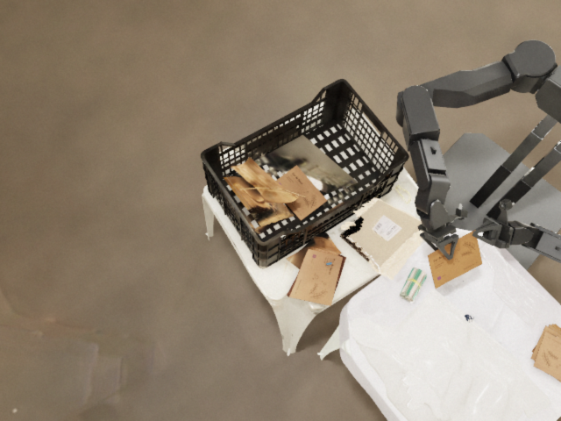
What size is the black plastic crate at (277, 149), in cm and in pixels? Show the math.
Actual size ~ 60.5 cm
Edges: (226, 214), (380, 121)
Size in the image = sqrt((380 - 226)**2 + (214 - 121)**2) = 180 px
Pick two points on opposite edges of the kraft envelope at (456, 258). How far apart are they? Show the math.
Actual size ~ 17.0 cm
Edges: (431, 272), (478, 246)
Size in the image = sqrt((478 - 431)**2 + (272 - 246)**2) = 54 px
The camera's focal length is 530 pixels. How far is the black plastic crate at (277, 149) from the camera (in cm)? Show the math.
Depth = focal length * actual size / size in the image = 530 * 60.5 / 180 = 178.1 cm
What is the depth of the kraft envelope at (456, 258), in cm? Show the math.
Depth = focal length * actual size / size in the image = 530 * 17.0 / 54 = 166.9 cm
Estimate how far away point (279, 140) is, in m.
1.919
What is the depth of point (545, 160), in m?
1.893
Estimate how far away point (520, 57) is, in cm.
153.5
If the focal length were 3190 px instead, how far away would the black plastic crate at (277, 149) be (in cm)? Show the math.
Depth = focal length * actual size / size in the image = 3190 * 60.5 / 180 = 1072.2 cm
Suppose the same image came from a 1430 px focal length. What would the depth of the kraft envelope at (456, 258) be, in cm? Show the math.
Depth = focal length * actual size / size in the image = 1430 * 17.0 / 54 = 450.2 cm
